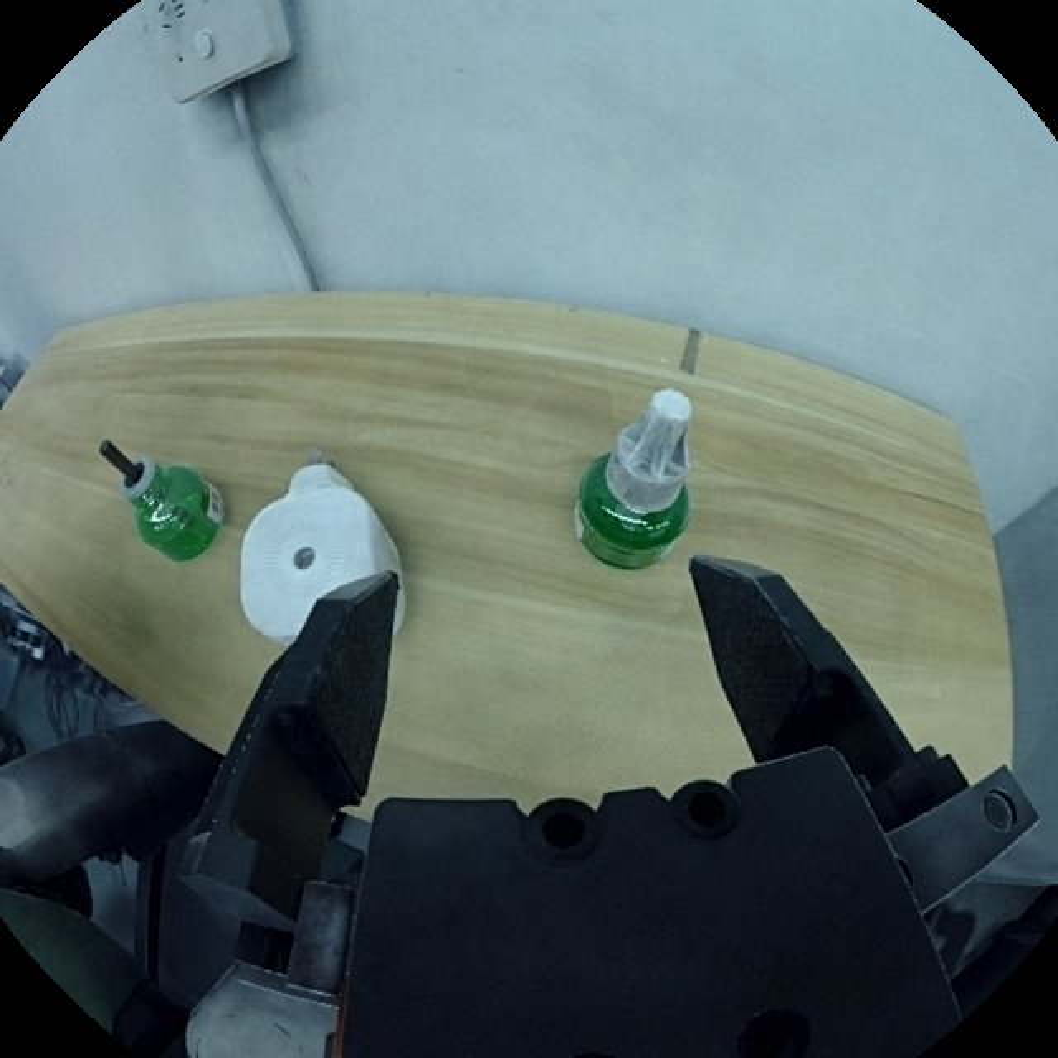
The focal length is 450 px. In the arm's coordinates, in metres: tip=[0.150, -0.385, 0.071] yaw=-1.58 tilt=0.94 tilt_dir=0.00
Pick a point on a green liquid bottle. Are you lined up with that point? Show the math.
Green liquid bottle: pixel (595, 521)
Spot straight below the gripper: (537, 644)
Gap right in the image ≈ 0.023 m
Gap up in the image ≈ 0.038 m
Image right, in the arm's axes = (cos(yaw), sin(yaw)) = (cos(-1.58), sin(-1.58)) = (-0.009, -1.000)
Image up, in the arm's axes = (-sin(yaw), cos(yaw)) = (1.000, -0.009)
Move = gap right · image right + gap up · image up = 0.023 · (-0.009, -1.000) + 0.038 · (1.000, -0.009) = (0.038, -0.023) m
Goal = tip + move = (0.150, -0.385) + (0.038, -0.023) = (0.188, -0.408) m
Length of the move = √(0.038² + (-0.023)²) = 0.044 m
Lined up (within 0.02 m)? 0.044 ≥ 0.02, so no
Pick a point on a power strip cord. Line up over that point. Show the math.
Power strip cord: pixel (311, 278)
Spot straight below the gripper: (537, 644)
Gap right in the image ≈ -0.155 m
Gap up in the image ≈ 0.262 m
Image right, in the arm's axes = (cos(yaw), sin(yaw)) = (cos(-1.58), sin(-1.58)) = (-0.009, -1.000)
Image up, in the arm's axes = (-sin(yaw), cos(yaw)) = (1.000, -0.009)
Move = gap right · image right + gap up · image up = -0.155 · (-0.009, -1.000) + 0.262 · (1.000, -0.009) = (0.263, 0.153) m
Goal = tip + move = (0.150, -0.385) + (0.263, 0.153) = (0.413, -0.232) m
Length of the move = √(0.263² + 0.153²) = 0.304 m
Lined up before the move (within 0.02 m)? 0.304 ≥ 0.02, so no
